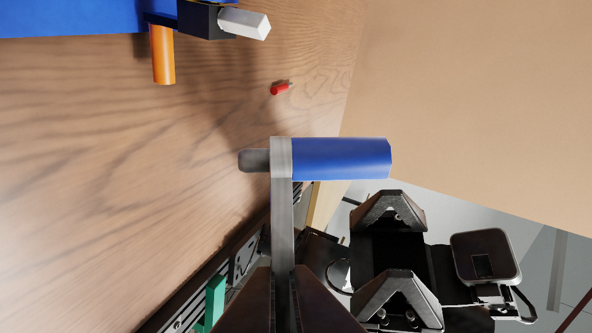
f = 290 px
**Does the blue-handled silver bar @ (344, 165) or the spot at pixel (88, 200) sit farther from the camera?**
the spot at pixel (88, 200)

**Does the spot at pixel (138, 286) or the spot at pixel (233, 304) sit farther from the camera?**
the spot at pixel (138, 286)

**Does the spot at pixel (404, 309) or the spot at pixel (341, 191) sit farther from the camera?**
the spot at pixel (341, 191)

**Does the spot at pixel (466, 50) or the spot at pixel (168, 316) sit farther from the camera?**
the spot at pixel (466, 50)

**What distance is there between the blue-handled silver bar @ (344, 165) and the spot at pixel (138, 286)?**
27.9 cm

